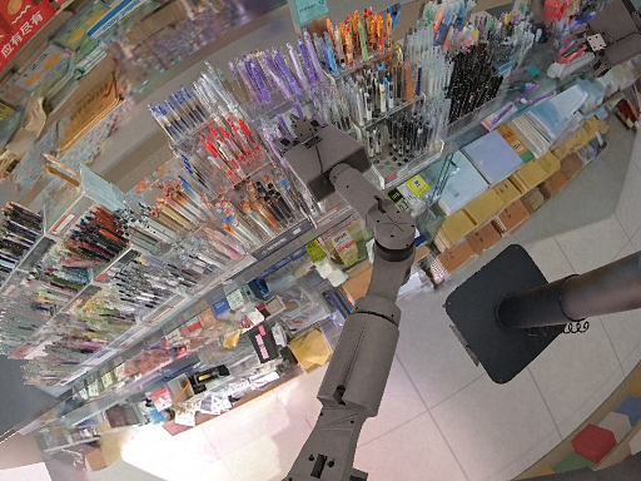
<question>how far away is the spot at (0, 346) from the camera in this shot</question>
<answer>about 52.9cm</answer>
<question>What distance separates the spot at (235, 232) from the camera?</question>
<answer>about 62.6cm</answer>
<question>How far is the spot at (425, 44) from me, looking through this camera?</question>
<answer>about 60.2cm</answer>
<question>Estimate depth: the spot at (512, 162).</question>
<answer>about 100.9cm</answer>
